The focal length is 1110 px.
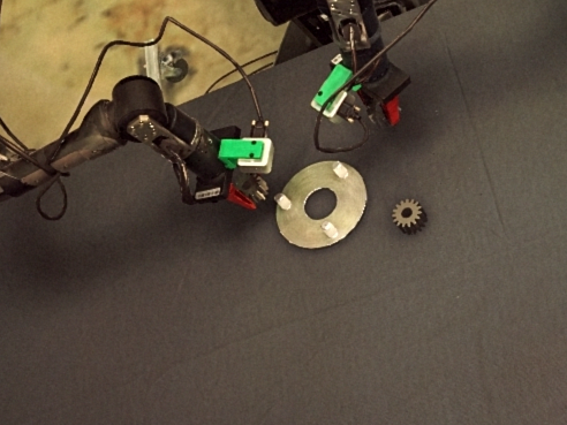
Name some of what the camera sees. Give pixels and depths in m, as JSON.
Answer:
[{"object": "silver planetary gear", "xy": [406, 221], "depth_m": 1.467}, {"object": "silver carrier plate", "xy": [329, 177], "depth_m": 1.574}]

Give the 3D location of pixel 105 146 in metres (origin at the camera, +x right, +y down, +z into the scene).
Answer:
(-0.221, -0.082, 1.394)

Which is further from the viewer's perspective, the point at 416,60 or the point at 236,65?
the point at 416,60

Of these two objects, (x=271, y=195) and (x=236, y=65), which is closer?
(x=236, y=65)

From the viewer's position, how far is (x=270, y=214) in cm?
159.9

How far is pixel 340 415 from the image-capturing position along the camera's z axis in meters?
1.41

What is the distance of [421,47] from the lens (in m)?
1.62

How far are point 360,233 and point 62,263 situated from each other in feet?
1.61

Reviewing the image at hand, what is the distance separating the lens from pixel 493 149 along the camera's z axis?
4.885 feet

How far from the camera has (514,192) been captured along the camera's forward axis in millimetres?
1445

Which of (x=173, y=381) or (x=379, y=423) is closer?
(x=379, y=423)

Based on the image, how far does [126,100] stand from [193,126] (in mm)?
101

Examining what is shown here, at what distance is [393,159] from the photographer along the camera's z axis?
5.090ft

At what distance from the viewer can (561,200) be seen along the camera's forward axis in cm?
141.1

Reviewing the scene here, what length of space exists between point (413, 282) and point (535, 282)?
16.2 centimetres

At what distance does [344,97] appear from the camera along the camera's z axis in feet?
4.60

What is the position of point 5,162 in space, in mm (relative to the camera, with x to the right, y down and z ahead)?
(-353, -63, 1433)

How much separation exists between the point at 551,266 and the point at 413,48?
0.42m
